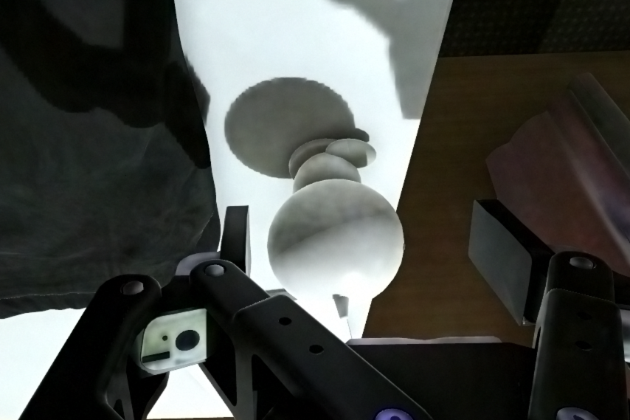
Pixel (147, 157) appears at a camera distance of 17 centimetres.
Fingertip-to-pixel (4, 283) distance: 17 centimetres.
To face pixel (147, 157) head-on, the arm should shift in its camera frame up.
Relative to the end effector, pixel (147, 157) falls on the left.
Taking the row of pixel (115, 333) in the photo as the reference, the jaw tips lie above it.
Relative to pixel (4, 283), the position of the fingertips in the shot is higher.
